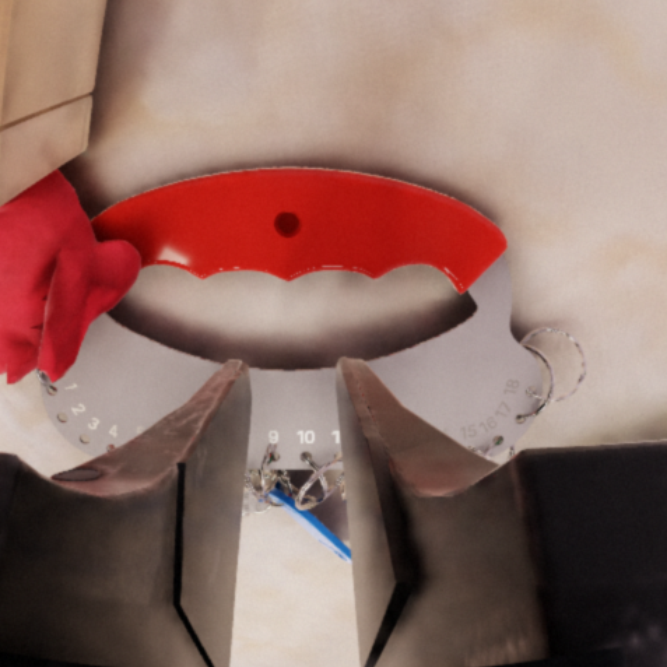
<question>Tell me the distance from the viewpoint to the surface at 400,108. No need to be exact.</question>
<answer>around 0.15 m</answer>
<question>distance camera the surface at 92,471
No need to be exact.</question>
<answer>around 0.07 m</answer>
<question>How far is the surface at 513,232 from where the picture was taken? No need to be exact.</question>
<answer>around 0.16 m</answer>
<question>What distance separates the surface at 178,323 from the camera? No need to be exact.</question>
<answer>around 0.17 m</answer>
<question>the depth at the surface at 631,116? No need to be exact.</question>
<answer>around 0.15 m</answer>
